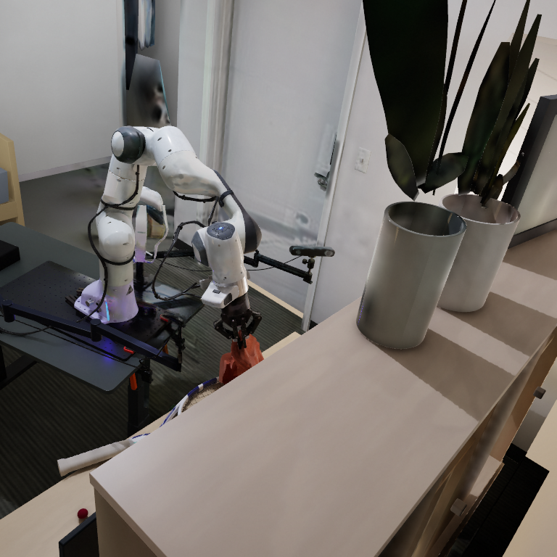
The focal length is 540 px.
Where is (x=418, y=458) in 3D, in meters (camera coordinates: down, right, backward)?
(0.215, 0.168, -0.650)

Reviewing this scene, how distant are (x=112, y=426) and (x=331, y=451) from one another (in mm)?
2092

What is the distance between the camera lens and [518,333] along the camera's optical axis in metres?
0.898

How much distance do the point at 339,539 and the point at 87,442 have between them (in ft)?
6.971

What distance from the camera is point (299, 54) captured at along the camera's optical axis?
2810 millimetres

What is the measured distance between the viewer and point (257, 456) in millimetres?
622

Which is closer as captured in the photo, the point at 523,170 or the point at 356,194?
the point at 523,170

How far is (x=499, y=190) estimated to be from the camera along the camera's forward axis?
0.954 metres

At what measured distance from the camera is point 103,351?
1.814 meters

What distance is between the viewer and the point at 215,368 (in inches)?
114.86

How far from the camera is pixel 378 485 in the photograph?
0.609 metres

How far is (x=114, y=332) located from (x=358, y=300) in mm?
736

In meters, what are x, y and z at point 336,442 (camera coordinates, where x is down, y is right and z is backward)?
(0.198, 0.070, -0.654)

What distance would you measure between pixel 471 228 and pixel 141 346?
85.9 cm

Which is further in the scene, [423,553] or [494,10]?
[494,10]

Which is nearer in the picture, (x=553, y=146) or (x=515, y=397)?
(x=553, y=146)

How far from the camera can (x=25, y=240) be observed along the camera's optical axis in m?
2.313
